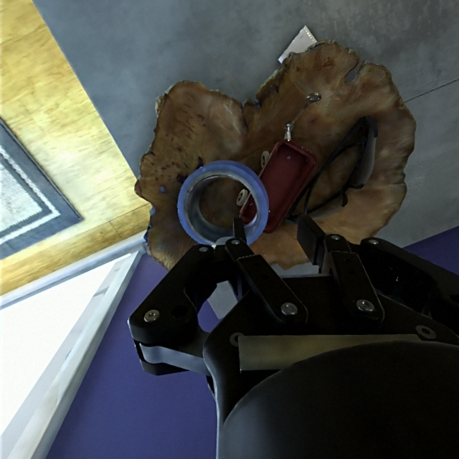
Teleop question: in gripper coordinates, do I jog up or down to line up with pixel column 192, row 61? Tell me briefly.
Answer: Go up.
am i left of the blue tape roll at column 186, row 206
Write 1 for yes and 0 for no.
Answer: 0
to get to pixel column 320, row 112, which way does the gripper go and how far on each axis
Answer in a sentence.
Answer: Move the gripper 2.6 in right, 3.3 in up and 4.2 in forward.
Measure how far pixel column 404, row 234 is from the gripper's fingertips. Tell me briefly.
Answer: 12.3 in, roughly.
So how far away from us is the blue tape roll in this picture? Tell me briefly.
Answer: 9.0 in from the camera.
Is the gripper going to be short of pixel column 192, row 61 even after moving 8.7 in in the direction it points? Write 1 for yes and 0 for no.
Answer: 0
